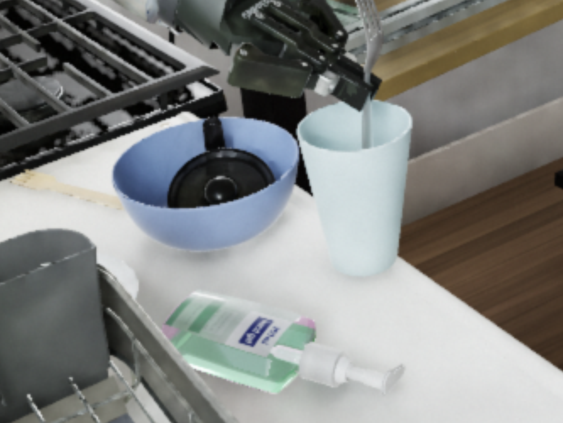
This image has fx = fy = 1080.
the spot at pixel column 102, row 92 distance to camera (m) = 1.22
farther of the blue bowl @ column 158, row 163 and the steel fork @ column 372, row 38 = blue bowl
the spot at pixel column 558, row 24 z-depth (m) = 2.70
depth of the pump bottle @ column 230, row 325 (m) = 0.80
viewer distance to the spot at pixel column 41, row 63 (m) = 1.33
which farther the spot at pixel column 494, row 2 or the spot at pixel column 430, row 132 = spot at pixel column 430, row 132
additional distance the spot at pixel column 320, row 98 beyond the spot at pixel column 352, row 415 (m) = 1.64
